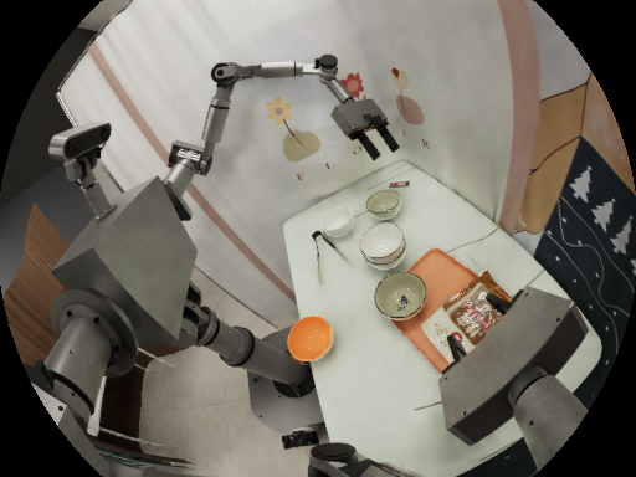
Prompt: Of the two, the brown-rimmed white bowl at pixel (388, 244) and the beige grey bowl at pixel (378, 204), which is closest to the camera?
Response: the brown-rimmed white bowl

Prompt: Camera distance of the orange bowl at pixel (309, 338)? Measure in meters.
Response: 0.517 meters

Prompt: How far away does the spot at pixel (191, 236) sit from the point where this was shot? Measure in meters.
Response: 0.902 meters

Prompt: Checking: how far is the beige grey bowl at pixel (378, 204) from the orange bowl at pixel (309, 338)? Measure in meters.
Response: 0.477 meters

